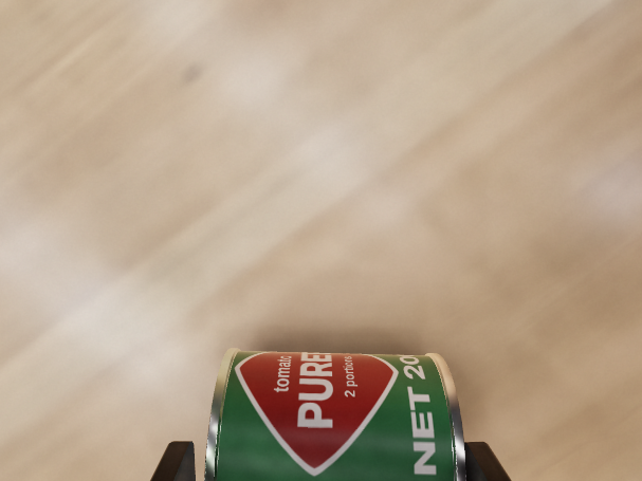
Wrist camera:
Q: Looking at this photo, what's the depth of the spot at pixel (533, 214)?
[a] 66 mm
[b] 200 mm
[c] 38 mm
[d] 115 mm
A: [b] 200 mm
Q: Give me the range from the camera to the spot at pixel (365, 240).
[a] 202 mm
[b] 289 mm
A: [a] 202 mm
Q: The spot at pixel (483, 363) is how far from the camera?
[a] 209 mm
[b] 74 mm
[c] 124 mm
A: [a] 209 mm
